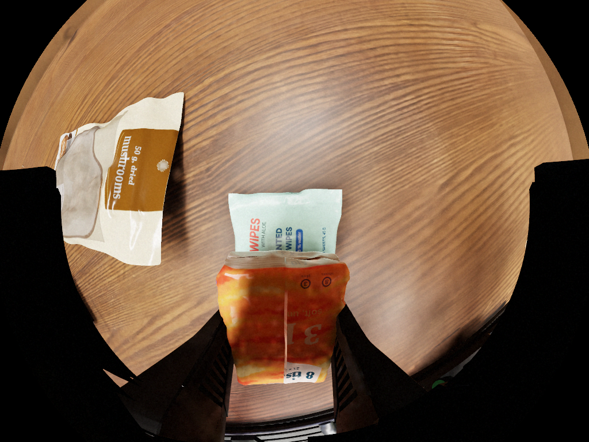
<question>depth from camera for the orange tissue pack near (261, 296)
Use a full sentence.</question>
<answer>By my estimate, the orange tissue pack near (261, 296) is 78 mm from the camera.</answer>
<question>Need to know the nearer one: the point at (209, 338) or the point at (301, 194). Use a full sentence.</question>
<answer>Of the two, the point at (209, 338) and the point at (301, 194), the one nearest the camera is the point at (209, 338).</answer>
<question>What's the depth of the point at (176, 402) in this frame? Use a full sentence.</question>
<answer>Measured from the camera, the point at (176, 402) is 36 mm away.</answer>
